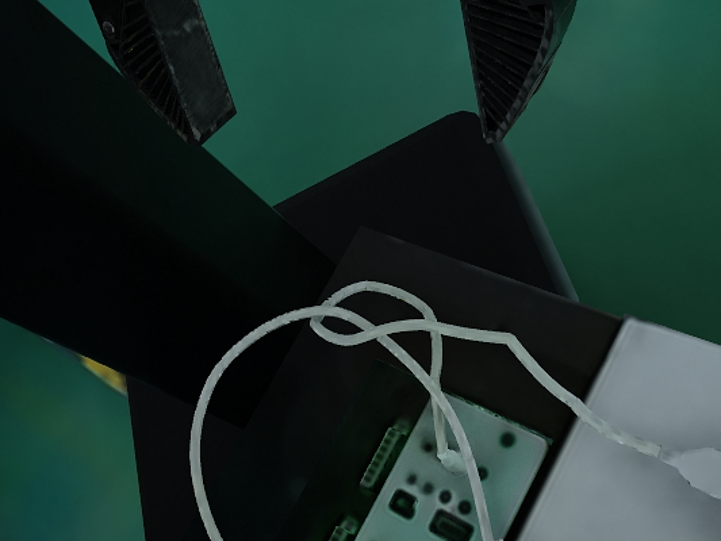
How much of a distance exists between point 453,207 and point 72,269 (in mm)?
525

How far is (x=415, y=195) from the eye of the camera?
1.07m

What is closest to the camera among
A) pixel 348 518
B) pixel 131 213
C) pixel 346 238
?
pixel 348 518

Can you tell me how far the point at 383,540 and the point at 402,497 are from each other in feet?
0.07

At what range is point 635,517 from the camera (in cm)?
33.5

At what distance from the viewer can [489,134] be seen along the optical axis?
256mm

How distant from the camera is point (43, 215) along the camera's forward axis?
56.7 centimetres

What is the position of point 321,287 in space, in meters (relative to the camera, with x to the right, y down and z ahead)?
(-0.040, 0.017, 0.905)

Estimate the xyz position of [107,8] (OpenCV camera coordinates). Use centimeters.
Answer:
(-8.4, -8.7, 29.2)

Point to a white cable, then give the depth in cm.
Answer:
[214,375], 37.4 cm

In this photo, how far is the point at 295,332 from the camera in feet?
2.60

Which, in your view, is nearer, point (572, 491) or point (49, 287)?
point (572, 491)

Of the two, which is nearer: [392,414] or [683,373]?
[683,373]

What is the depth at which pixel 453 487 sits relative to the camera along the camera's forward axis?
1.236ft

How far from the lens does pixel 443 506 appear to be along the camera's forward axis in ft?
1.23

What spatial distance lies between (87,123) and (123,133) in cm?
4.7

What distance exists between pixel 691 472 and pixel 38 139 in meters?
0.41

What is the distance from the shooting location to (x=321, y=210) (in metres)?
1.12
